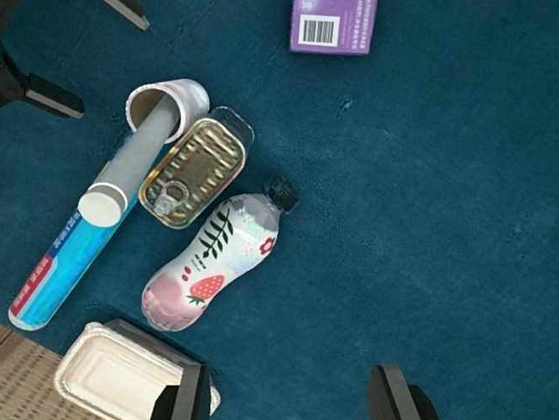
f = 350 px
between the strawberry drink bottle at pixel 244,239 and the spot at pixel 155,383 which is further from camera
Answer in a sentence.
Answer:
In terms of distance to the camera, between the strawberry drink bottle at pixel 244,239 and the spot at pixel 155,383 the larger belongs to the spot at pixel 155,383.
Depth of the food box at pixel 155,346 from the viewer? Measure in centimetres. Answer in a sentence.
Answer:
Looking through the camera, the food box at pixel 155,346 is about 43.7 cm away.
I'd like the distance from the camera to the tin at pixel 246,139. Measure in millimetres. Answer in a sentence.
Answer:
Looking through the camera, the tin at pixel 246,139 is about 307 mm away.
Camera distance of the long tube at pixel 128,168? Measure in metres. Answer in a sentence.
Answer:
From where the picture was taken, the long tube at pixel 128,168 is about 0.191 m away.
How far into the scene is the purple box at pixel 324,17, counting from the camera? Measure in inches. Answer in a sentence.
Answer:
In this image, the depth of the purple box at pixel 324,17 is roughly 11.6 in.
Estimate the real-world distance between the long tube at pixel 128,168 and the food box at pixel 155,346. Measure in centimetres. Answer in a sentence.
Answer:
The food box at pixel 155,346 lies at a distance from the long tube at pixel 128,168 of about 32.0 cm.
